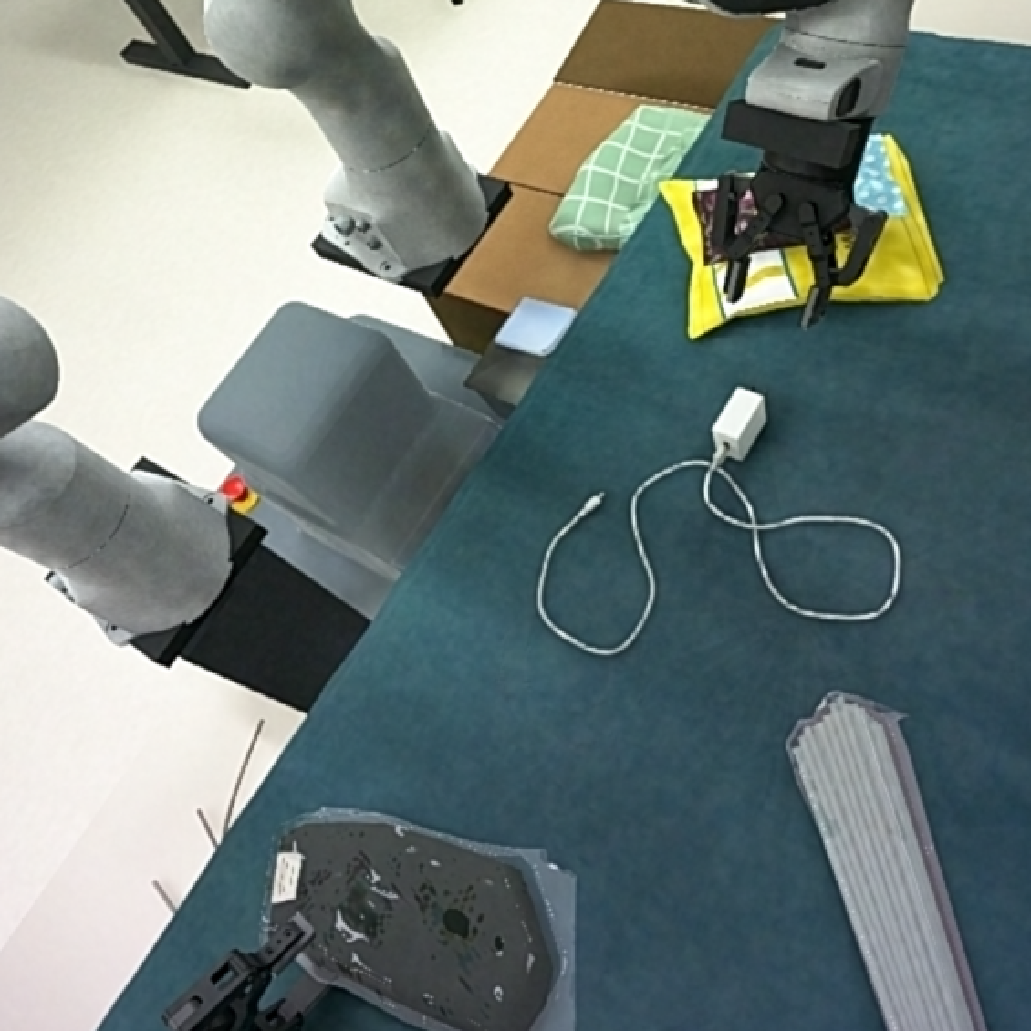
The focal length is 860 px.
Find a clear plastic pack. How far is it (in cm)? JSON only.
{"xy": [878, 842], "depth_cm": 61.9}
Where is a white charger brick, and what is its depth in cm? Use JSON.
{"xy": [741, 427], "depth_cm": 78.0}
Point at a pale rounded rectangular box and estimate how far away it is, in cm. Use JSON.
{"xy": [542, 338], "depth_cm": 115.2}
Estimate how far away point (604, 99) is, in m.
1.396
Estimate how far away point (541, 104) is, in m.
1.433
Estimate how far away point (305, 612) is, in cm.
101.6
